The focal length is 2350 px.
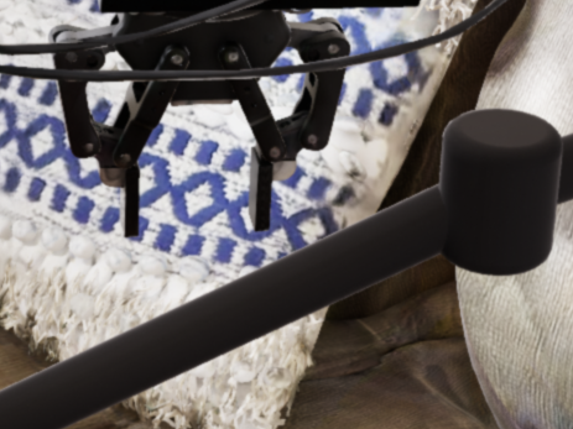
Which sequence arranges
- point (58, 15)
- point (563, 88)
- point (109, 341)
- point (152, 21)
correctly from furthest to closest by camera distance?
1. point (58, 15)
2. point (563, 88)
3. point (152, 21)
4. point (109, 341)

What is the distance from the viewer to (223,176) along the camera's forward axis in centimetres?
153.9

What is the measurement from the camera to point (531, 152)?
1.500 feet

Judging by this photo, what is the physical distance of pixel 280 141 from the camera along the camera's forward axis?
1123 mm

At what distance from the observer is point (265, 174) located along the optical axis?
1133 mm

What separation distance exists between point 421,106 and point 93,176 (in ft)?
0.73

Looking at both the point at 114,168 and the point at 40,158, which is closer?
the point at 114,168

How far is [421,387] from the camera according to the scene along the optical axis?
1.62 m

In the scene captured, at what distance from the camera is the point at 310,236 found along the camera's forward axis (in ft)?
5.00

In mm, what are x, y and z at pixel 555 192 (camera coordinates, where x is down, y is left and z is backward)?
(-4, -53, -465)

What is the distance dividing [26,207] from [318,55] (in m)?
0.52

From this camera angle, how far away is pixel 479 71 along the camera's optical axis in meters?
1.71

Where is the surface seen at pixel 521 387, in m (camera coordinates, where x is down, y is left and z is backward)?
(0.111, -0.151, -1.510)

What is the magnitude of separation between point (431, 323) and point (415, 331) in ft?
0.05

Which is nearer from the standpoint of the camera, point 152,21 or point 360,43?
point 152,21

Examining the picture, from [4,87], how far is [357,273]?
1.18 meters

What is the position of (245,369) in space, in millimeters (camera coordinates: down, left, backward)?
(98, 26, -1488)

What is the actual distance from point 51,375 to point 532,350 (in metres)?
1.03

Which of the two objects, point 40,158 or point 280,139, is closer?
point 280,139

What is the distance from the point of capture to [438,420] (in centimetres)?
156.2

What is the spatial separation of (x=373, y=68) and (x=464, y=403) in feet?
0.82

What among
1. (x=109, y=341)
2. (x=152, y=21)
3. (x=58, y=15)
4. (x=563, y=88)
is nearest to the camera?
(x=109, y=341)

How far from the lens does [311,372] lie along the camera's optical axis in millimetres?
1649
